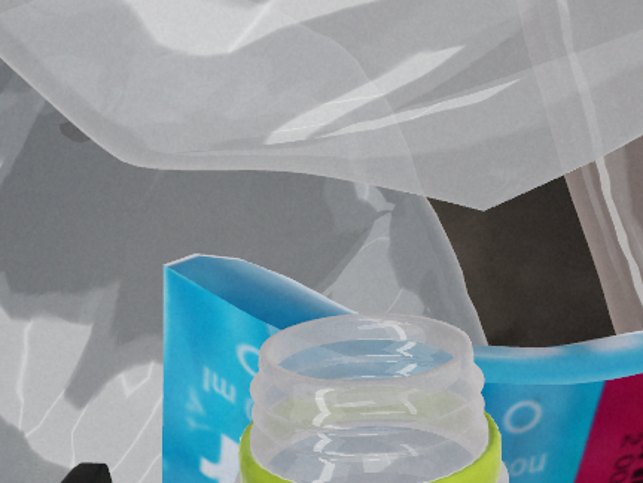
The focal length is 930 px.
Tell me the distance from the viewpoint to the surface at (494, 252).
The depth is 7.3 inches.
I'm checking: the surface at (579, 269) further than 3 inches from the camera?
Yes.
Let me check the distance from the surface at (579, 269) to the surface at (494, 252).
It comes to 0.7 inches.
